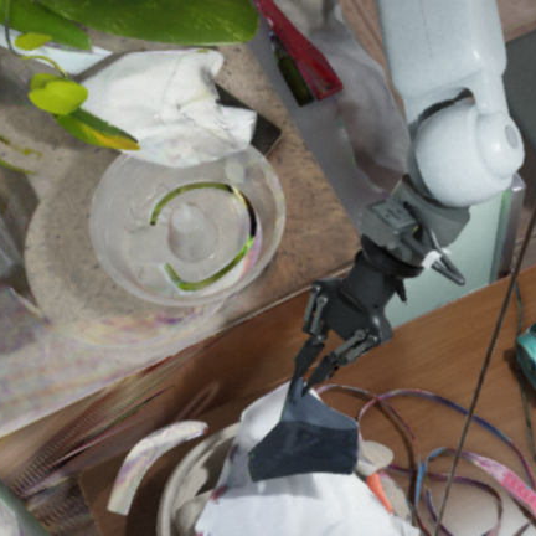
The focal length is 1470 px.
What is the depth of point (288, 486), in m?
1.66
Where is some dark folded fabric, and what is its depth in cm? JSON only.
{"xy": [302, 427], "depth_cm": 153.1}
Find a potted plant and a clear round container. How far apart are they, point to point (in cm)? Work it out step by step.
Potted plant: at (178, 15), depth ~ 172.1 cm
Clear round container: at (124, 204), depth ~ 170.8 cm
Gap across the image ~ 23.0 cm
Depth gap = 172.1 - 170.8 = 1.3 cm
Total distance = sqrt(gap across the image**2 + depth gap**2) = sqrt(23.0**2 + 1.3**2) = 23.0 cm
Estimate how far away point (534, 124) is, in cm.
243.6
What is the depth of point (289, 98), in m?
1.90
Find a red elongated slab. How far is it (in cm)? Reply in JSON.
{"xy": [305, 58], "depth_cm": 191.9}
